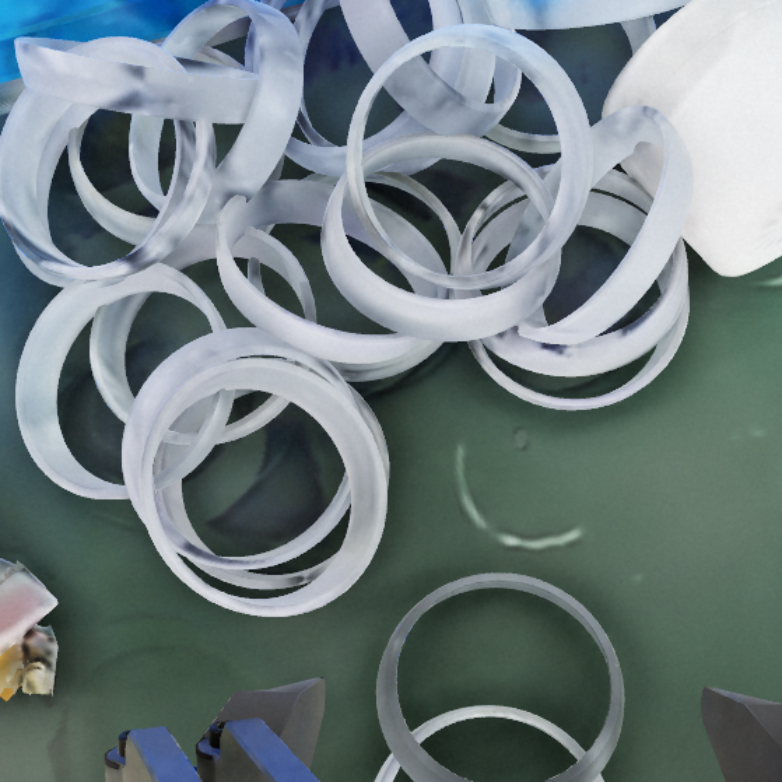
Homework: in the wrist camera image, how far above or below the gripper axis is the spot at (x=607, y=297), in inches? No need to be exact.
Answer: 3 up
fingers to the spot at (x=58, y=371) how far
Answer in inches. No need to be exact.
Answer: 6
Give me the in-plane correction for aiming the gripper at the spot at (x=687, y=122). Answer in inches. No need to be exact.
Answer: 2 right, 5 up
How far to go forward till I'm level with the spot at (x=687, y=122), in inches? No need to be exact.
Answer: 2
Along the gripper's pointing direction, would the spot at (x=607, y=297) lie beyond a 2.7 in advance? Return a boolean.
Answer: False
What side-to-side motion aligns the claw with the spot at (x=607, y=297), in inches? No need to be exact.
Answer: 1 right
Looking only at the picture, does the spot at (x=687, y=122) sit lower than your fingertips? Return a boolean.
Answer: False
